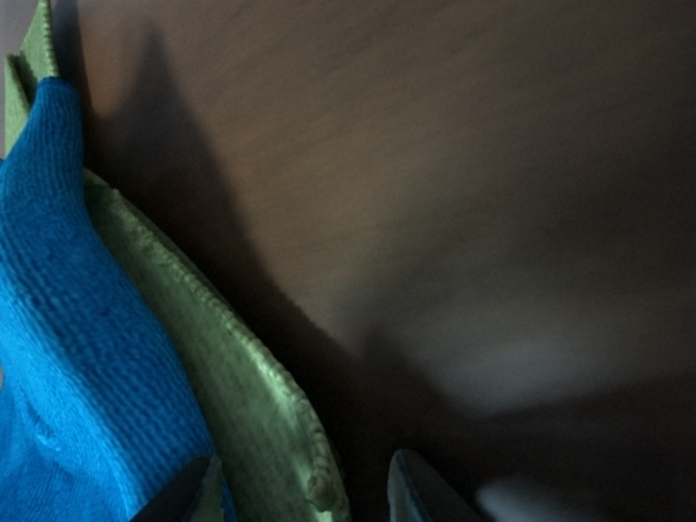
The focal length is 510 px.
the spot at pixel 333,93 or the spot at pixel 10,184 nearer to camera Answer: The spot at pixel 333,93
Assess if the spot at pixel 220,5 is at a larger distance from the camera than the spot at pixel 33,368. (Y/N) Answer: N
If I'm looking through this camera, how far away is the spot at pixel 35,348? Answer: Roughly 10.5 centimetres
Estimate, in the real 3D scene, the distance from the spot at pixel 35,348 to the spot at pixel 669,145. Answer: Roughly 11.6 centimetres
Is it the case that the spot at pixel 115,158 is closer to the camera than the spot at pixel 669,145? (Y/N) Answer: N
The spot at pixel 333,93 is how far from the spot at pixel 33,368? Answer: Roughly 11.9 centimetres
